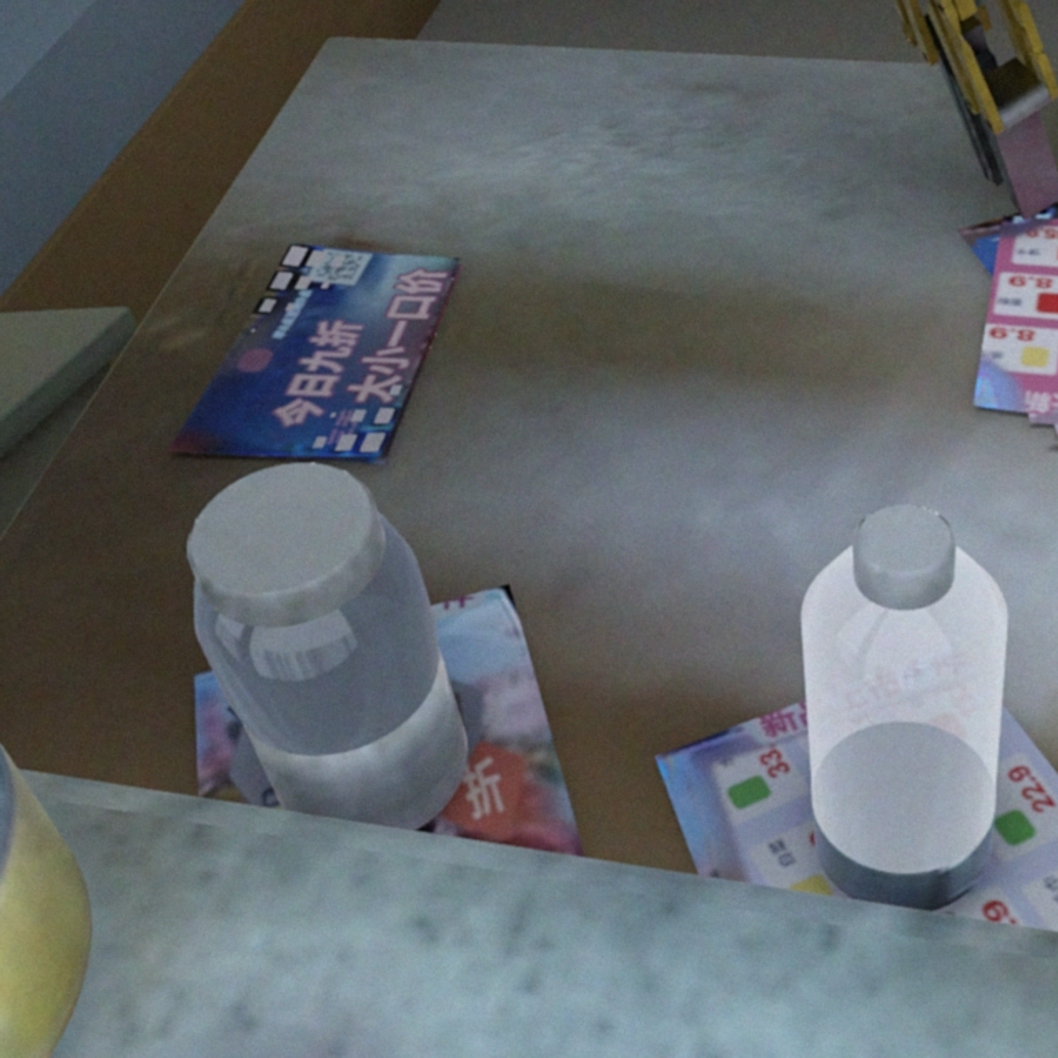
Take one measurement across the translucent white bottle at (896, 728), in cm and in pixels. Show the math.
Actual size: about 5.6 cm
Endpoints: (808, 727), (999, 730)
Size in pixels = sqrt((999 - 808)^2 + (730 - 727)^2) = 191 px
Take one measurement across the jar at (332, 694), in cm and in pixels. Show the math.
Actual size: about 6.6 cm
Endpoints: (244, 726), (440, 655)
Size in pixels = sqrt((440 - 244)^2 + (726 - 655)^2) = 208 px
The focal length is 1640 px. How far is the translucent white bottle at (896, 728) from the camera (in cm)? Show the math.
Distance from the camera = focal length * actual size / size in pixels = 1640 * 5.6 / 191 = 48.1 cm
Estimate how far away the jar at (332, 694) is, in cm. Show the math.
Distance from the camera = focal length * actual size / size in pixels = 1640 * 6.6 / 208 = 52.0 cm
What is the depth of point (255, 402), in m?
0.734
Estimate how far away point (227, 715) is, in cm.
61.2
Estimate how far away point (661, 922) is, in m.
0.352
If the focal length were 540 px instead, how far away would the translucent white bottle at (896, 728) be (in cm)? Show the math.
Distance from the camera = focal length * actual size / size in pixels = 540 * 5.6 / 191 = 15.8 cm
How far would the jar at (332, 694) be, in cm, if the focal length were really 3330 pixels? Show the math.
Distance from the camera = focal length * actual size / size in pixels = 3330 * 6.6 / 208 = 105.7 cm
